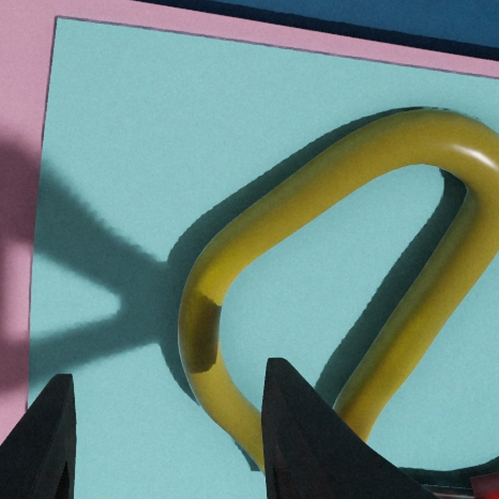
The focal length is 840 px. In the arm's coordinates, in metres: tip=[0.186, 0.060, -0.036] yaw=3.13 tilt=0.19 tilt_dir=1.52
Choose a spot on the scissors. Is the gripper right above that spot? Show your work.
Scissors: pixel (483, 238)
Going straight down, the gripper lands at: (168, 307)
Gap right in the image ~ 0.049 m
Gap up in the image ~ 0.027 m
Image right, in the arm's axes = (cos(yaw), sin(yaw)) = (cos(3.13), sin(3.13)) = (-1.000, 0.012)
Image up, in the arm's axes = (-sin(yaw), cos(yaw)) = (-0.012, -1.000)
Move = gap right * image right + gap up * image up = 0.049 * (-1.000, 0.012) + 0.027 * (-0.012, -1.000) = (-0.049, -0.026) m
New position = tip + move = (0.186, 0.060) + (-0.049, -0.026) = (0.137, 0.034) m
Length of the move = sqrt((-0.049)**2 + (-0.026)**2) = 0.055 m
Lined up (within 0.02 m)? 0.055 >= 0.02, so no
